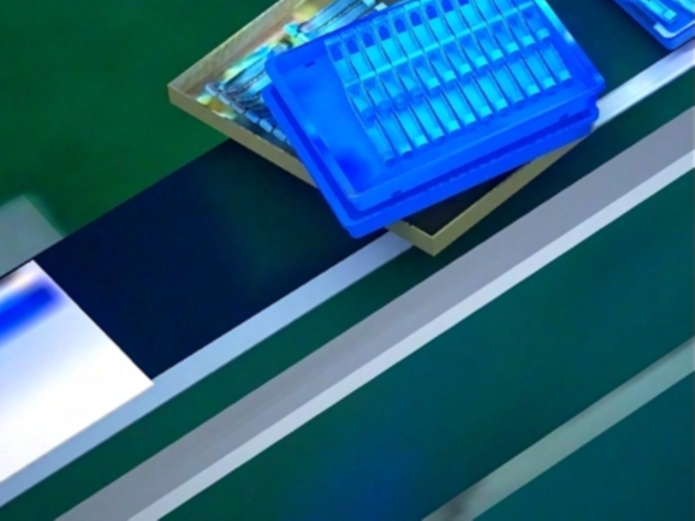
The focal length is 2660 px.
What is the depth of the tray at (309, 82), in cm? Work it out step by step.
Real span: about 45.8 cm
Opposite edges: (309, 138), (561, 22)
Span in the image = sqrt((561 - 309)^2 + (138 - 22)^2) = 277 px
Depth = focal length * real span / span in the image = 2660 * 45.8 / 277 = 439.8 cm
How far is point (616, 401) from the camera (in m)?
4.084
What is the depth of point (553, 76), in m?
4.266
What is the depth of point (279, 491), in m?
4.035
